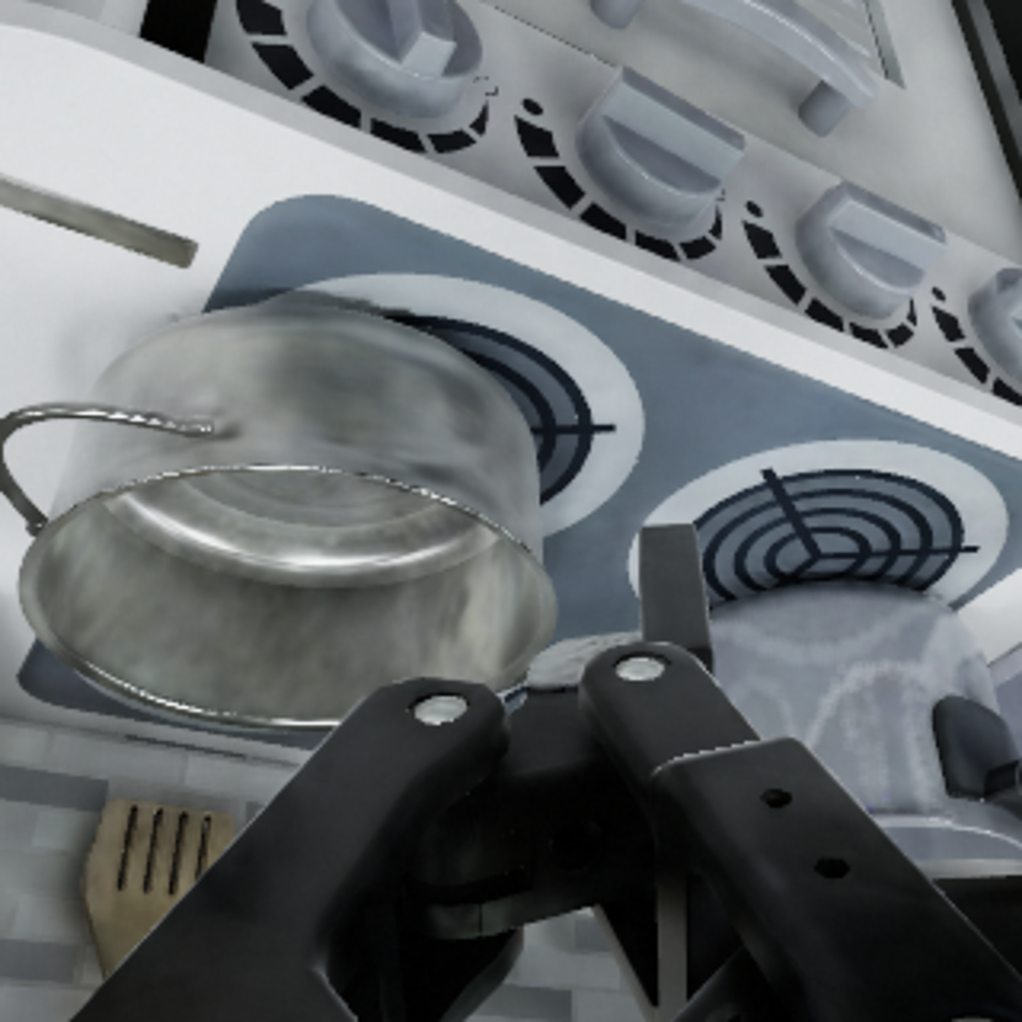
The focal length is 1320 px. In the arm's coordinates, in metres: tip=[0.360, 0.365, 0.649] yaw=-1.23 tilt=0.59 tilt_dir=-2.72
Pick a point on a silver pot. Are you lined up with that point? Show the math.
Silver pot: at (247, 554)
Going straight down, the gripper lands: above the picture
Error right in the picture ≈ -0.141 m
Error up in the picture ≈ -0.167 m
Picture right, in the arm's axes = (cos(yaw), sin(yaw)) = (cos(-1.23), sin(-1.23)) = (0.334, -0.942)
Picture up, in the arm's axes = (-sin(yaw), cos(yaw)) = (0.942, 0.334)
Move = error right · picture right + error up · picture up = -0.141 · (0.334, -0.942) + (-0.167) · (0.942, 0.334) = (-0.204, 0.077) m
Target = tip + move = (0.360, 0.365) + (-0.204, 0.077) = (0.156, 0.442) m
Length of the move = √((-0.204)² + 0.077²) = 0.218 m
Lined up (within 0.02 m)? 0.218 ≥ 0.02, so no
